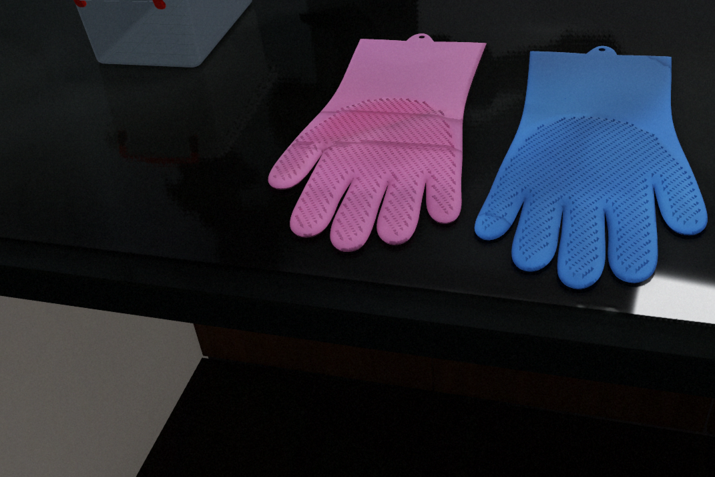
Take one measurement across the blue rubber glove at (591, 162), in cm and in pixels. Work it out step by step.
Real size: about 15.2 cm
Endpoints: (514, 137), (702, 198)
Size in pixels = sqrt((702 - 514)^2 + (198 - 137)^2) = 198 px
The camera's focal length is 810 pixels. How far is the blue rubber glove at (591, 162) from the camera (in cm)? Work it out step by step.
Distance = focal length * real size / size in pixels = 810 * 15.2 / 198 = 62.2 cm
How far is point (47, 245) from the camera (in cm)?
59.6
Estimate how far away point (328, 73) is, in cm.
77.1
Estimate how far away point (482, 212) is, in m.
0.576
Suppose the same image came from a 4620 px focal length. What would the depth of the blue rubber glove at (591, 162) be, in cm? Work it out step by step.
Distance = focal length * real size / size in pixels = 4620 * 15.2 / 198 = 354.7 cm
